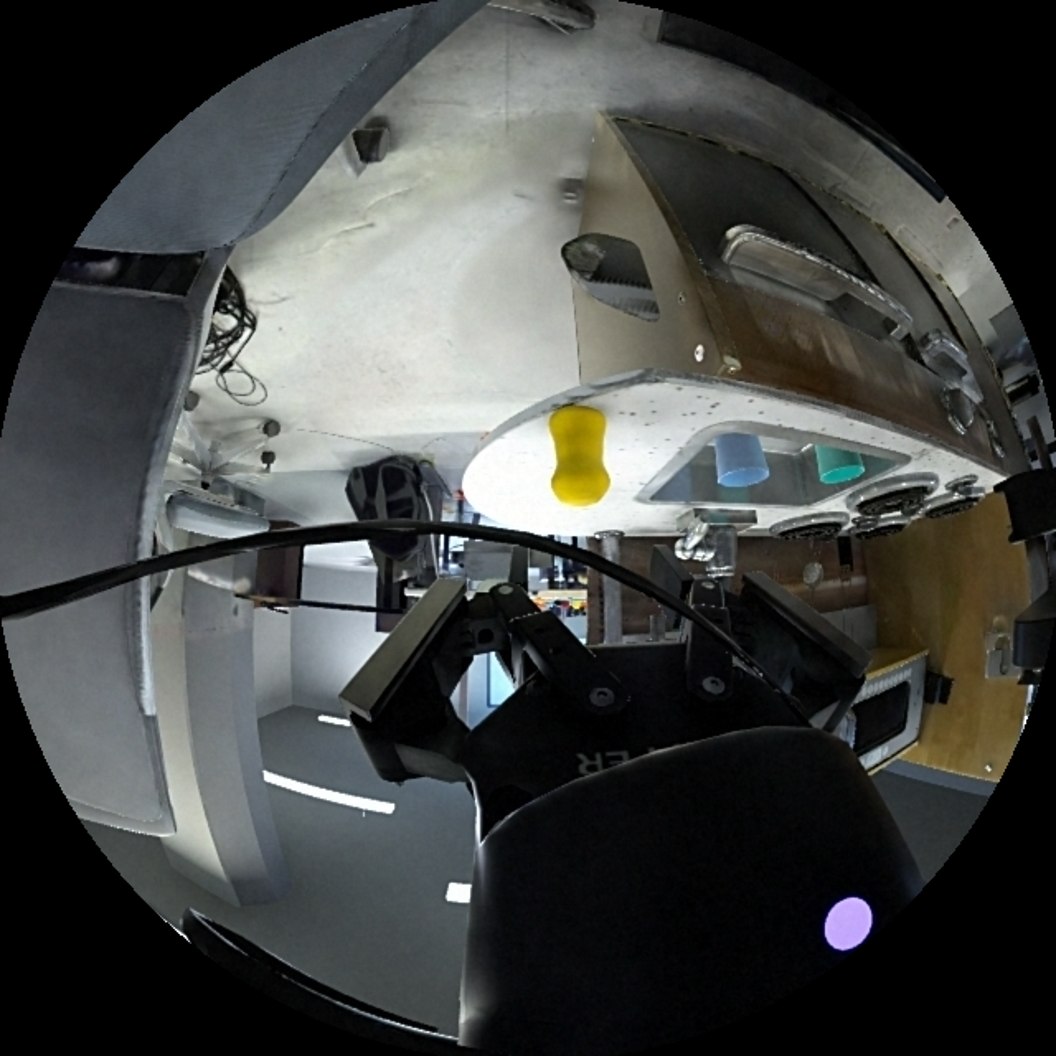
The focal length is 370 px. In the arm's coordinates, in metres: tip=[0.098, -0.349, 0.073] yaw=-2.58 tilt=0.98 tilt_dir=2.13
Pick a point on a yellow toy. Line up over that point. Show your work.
Yellow toy: at (575, 467)
Spot straight below the gripper: (586, 474)
Offset right in the picture ≈ -0.006 m
Offset up in the picture ≈ -0.001 m
Picture right, in the arm's axes = (cos(yaw), sin(yaw)) = (cos(-2.58), sin(-2.58)) = (-0.846, -0.533)
Picture up, in the arm's axes = (-sin(yaw), cos(yaw)) = (0.533, -0.846)
Move = offset right × picture right + offset up × picture up = -0.006 × (-0.846, -0.533) + (-0.001) × (0.533, -0.846) = (0.005, 0.004) m
New position = tip + move = (0.098, -0.349) + (0.005, 0.004) = (0.103, -0.345) m
Length of the move = √(0.005² + 0.004²) = 0.006 m
Lined up to begin with (within 0.02 m)? 0.006 < 0.02, so yes
